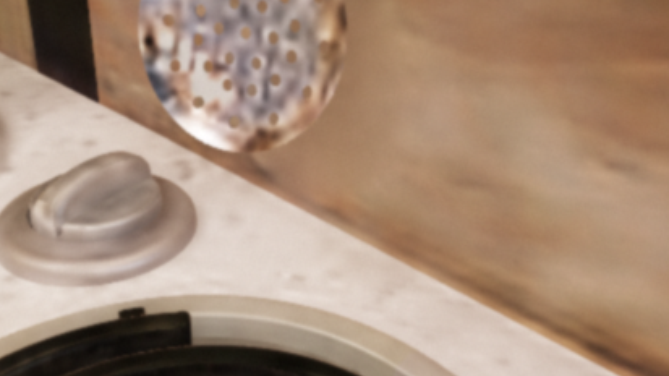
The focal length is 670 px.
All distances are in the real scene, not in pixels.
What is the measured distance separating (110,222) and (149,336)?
53mm

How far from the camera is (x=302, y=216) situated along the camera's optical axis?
203 millimetres

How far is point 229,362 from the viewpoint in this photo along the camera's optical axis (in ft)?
0.41

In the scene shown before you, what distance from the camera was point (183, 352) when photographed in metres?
0.12

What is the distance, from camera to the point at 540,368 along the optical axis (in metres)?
0.15

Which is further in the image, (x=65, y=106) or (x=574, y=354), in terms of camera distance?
(x=65, y=106)

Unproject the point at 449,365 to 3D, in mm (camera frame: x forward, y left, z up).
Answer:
(151, -26, -40)

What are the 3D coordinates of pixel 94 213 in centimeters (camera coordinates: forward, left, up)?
(17.7, 6.3, -0.7)

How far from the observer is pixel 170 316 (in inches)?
5.22

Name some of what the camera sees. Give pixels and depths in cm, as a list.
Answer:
- stove knob (101, 190): 18.1 cm

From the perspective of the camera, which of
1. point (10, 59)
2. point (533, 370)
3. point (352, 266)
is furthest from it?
point (10, 59)

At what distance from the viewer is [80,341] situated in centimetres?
12.6

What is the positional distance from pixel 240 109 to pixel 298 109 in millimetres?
14

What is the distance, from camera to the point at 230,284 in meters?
0.17

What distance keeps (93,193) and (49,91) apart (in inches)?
4.63

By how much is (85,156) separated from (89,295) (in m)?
0.08

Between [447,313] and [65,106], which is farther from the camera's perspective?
[65,106]

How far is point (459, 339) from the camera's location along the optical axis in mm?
159
